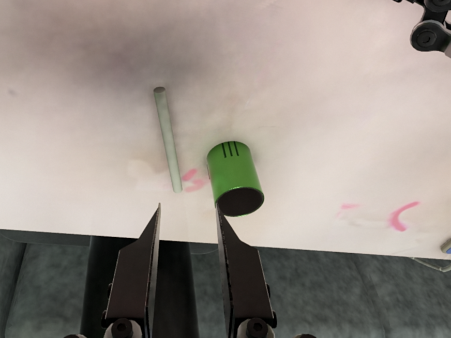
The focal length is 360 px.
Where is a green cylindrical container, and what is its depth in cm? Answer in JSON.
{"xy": [231, 169], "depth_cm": 25.3}
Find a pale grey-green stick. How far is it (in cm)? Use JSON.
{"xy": [160, 106], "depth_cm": 23.5}
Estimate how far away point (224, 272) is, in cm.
12.4
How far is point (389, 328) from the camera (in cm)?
91.3
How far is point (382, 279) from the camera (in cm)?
98.8
